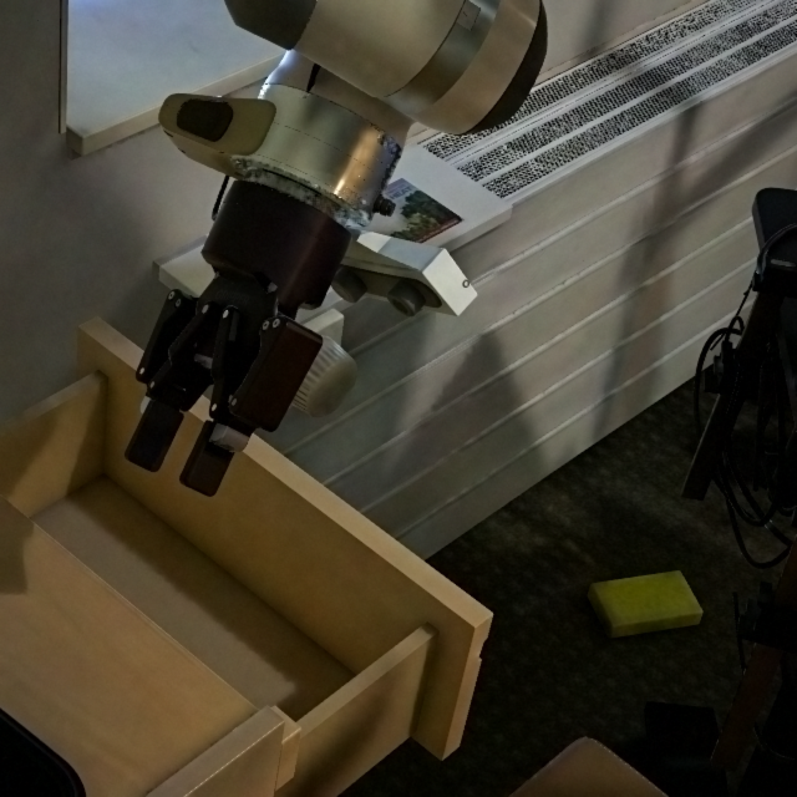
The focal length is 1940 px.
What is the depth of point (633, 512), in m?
2.337
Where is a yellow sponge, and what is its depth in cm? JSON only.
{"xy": [656, 600], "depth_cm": 219.9}
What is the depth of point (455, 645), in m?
1.275
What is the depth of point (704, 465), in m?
1.557
